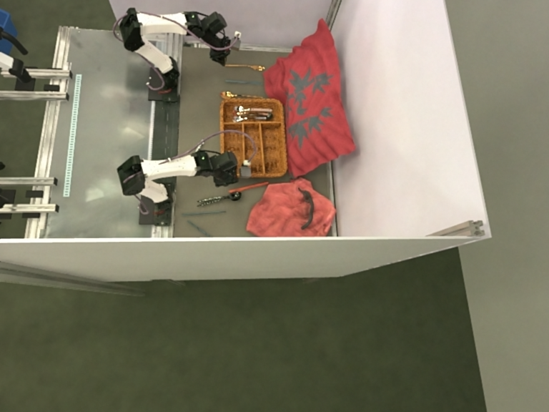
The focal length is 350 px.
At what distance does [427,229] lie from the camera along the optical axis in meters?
0.929

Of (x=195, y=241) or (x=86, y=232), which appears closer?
(x=195, y=241)

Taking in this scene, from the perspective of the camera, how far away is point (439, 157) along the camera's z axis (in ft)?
2.873

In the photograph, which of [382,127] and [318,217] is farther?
[318,217]

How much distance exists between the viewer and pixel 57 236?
1.478 meters

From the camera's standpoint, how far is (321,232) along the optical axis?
5.211 ft

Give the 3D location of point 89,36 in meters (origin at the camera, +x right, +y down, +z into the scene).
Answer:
(-0.918, -0.840, 1.751)

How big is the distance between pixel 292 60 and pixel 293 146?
1.352 feet

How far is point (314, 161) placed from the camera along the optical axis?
1.529 metres

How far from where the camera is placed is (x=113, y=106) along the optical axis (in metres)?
1.665

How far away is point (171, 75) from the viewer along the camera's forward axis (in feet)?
5.259

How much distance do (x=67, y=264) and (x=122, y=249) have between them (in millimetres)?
314

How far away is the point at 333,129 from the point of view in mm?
1445

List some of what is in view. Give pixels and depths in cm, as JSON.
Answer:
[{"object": "brown wicker divided basket", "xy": [278, 126], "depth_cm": 172.9}, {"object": "red crumpled cloth", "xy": [285, 208], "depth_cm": 159.9}]

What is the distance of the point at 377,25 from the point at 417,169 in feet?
2.004

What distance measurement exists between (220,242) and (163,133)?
1.158 meters

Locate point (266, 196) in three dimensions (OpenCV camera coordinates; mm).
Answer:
(-38, -44, 1611)

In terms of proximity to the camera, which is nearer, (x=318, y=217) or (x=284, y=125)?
(x=318, y=217)
